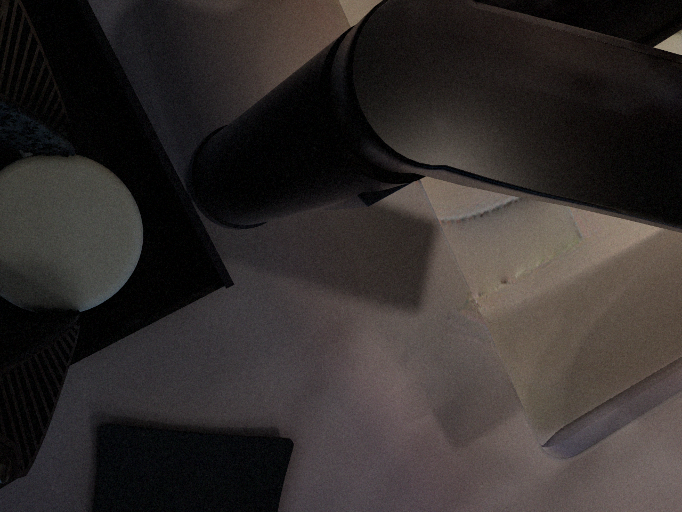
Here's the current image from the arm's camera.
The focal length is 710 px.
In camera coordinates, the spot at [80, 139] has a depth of 291 millimeters.
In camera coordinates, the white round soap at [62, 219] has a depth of 189 millimeters.
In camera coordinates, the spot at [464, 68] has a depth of 160 millimeters.
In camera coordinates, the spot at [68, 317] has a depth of 184 millimeters.
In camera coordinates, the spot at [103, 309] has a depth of 295 millimeters.
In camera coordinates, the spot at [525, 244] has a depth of 458 millimeters.
